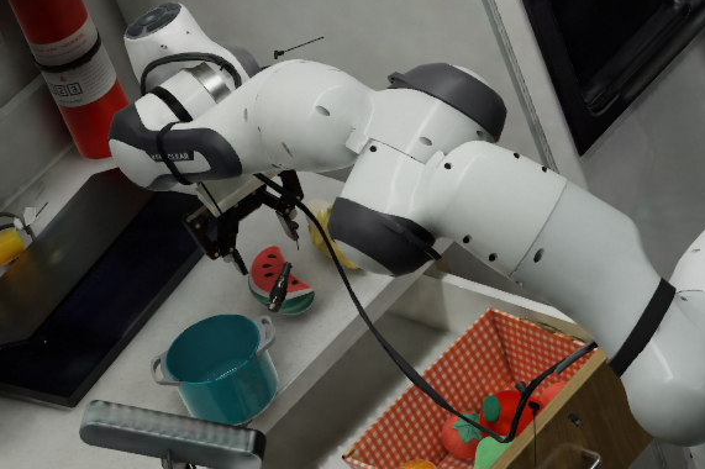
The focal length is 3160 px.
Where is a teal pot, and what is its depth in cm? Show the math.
Pixel: (232, 363)
Opposite edges: (150, 370), (276, 370)
Apparent span = 276 - 150 = 126 px
Physical span ≈ 14.1 cm
Depth = focal length * physical span / apparent span = 3160 * 14.1 / 126 = 353.6 cm
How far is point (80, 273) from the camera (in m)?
3.702
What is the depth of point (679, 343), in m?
2.933
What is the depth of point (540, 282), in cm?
297.6
